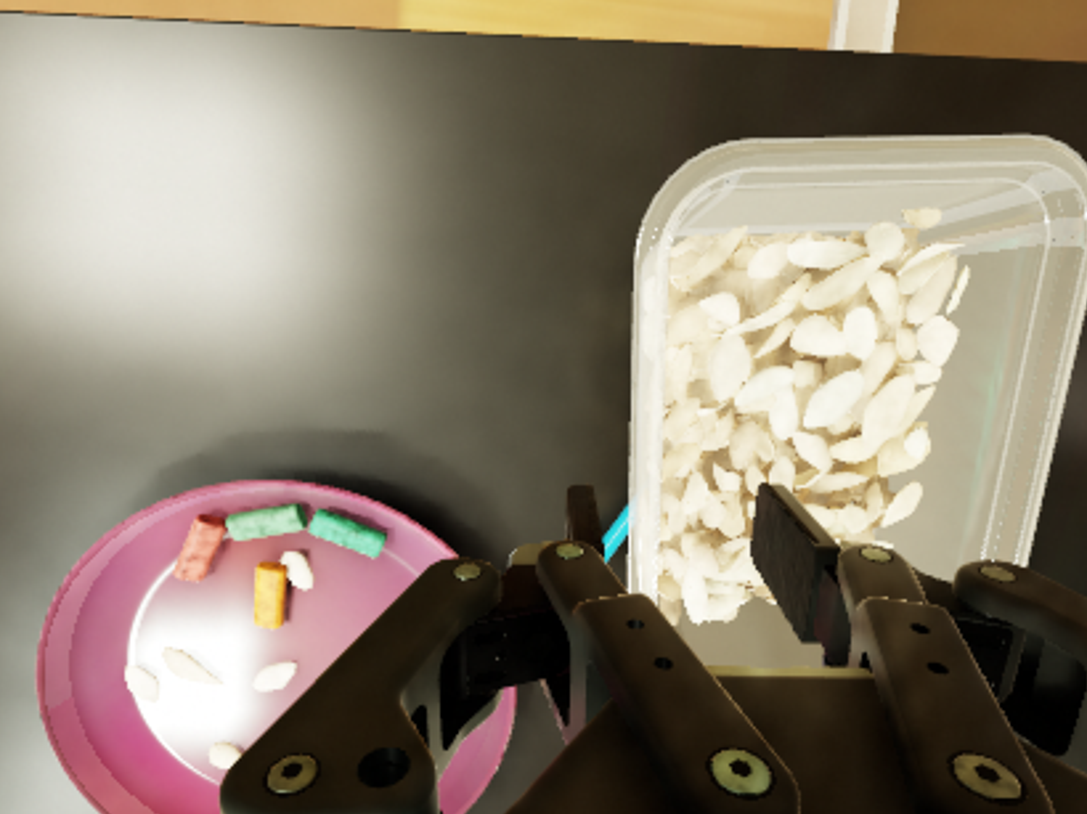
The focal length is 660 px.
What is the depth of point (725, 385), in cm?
22.5
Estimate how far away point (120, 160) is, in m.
0.233
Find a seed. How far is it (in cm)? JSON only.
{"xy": [841, 388], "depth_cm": 22.7}
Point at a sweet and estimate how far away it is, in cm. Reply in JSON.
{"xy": [266, 576], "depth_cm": 26.3}
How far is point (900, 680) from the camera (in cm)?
8.3
